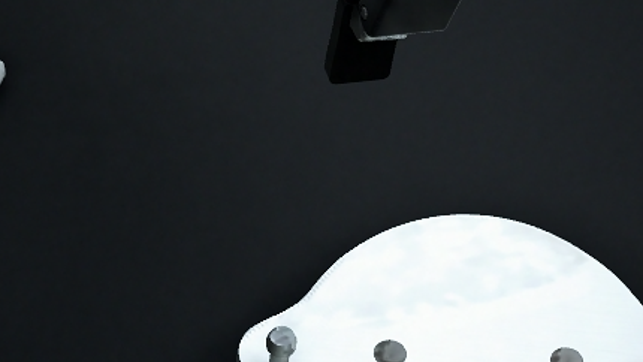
If you measured straight from point (269,97) to point (533,308) with a ruler, what would you get? (in m)
0.16 m
What depth does the camera see point (250,240) at? (in m)
1.40 m
Checking: how far is point (465,65) from my camera right now? (in m)
1.47 m
Report the depth value at point (533,308). (in m)
1.37 m
For this image, determine the depth of point (109,132). (in m)
1.43 m
Give me the depth of point (269,97). (in m)
1.45 m
From the viewpoint of this shot, is point (470,198) under 2.6 m away?
yes
